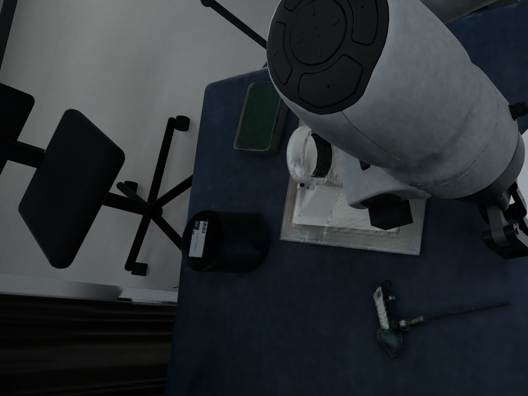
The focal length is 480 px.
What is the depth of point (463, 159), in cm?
28.8
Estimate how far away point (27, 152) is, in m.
1.65
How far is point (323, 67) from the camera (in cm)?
22.3
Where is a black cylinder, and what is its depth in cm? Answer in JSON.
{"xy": [235, 243], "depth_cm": 62.0}
